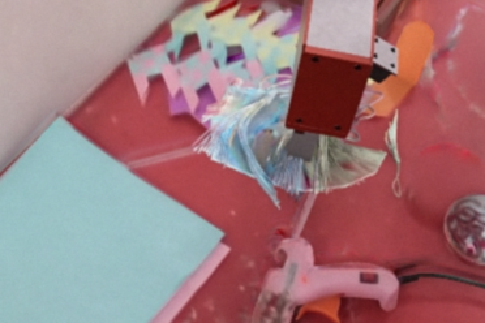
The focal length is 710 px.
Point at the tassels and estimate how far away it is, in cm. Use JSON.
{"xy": [237, 146], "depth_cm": 58.5}
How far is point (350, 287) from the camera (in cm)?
59.5
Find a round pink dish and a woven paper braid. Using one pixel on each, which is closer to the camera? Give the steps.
Round pink dish: pixel (475, 236), depth ≈ 64.4 cm
Woven paper braid: pixel (177, 74), depth ≈ 76.7 cm
Depths: 64.4 < 76.7
Answer: round pink dish
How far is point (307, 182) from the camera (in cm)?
57.7
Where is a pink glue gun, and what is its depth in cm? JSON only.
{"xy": [325, 287], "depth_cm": 59.3}
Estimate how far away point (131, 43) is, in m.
0.789
